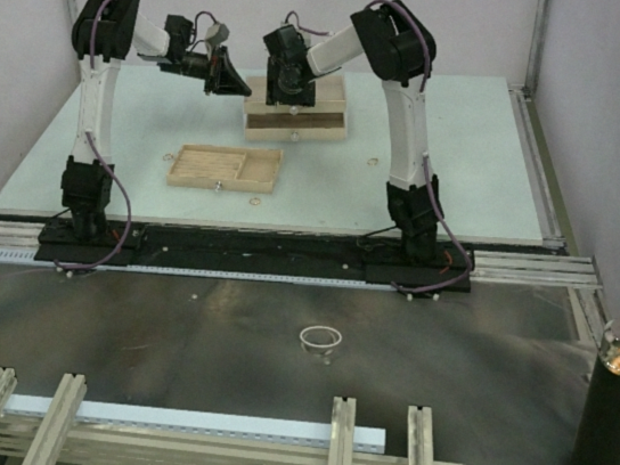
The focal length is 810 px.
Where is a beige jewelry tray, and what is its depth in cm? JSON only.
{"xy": [227, 172], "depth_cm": 171.7}
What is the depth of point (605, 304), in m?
1.355
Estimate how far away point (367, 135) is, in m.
1.859
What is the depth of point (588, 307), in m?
1.352
